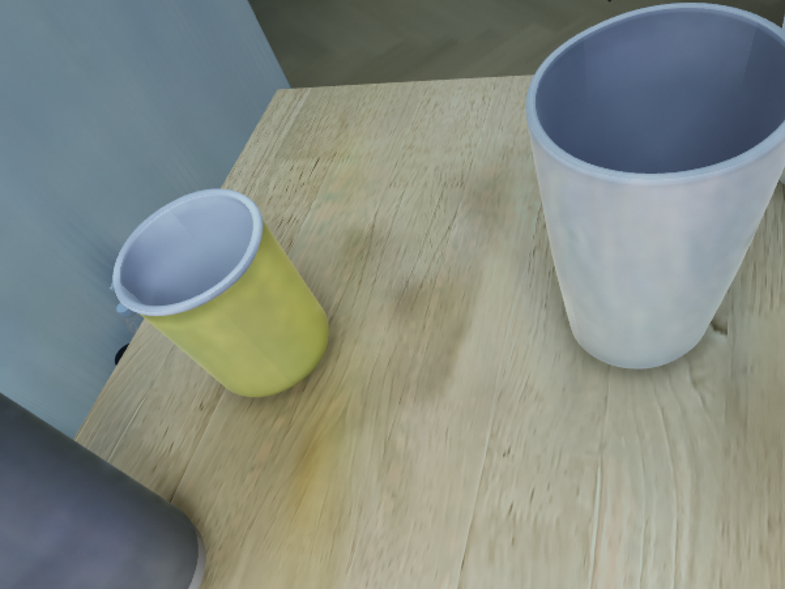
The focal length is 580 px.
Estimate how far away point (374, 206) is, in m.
0.380
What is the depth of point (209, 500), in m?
0.300
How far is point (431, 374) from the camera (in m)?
0.305
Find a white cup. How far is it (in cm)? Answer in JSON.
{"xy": [664, 166], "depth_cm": 25.4}
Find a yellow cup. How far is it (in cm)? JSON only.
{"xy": [199, 267], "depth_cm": 31.7}
